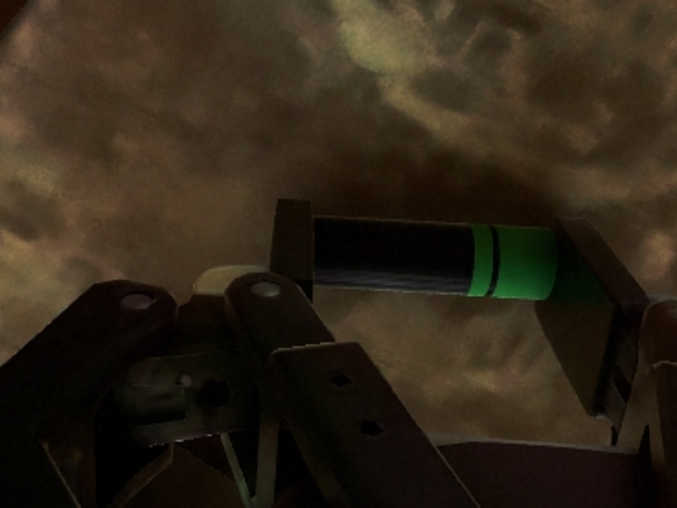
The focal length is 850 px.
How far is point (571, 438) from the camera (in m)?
0.197
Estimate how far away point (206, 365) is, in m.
0.119
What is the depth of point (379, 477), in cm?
8.1
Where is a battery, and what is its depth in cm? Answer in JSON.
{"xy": [396, 262], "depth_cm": 16.1}
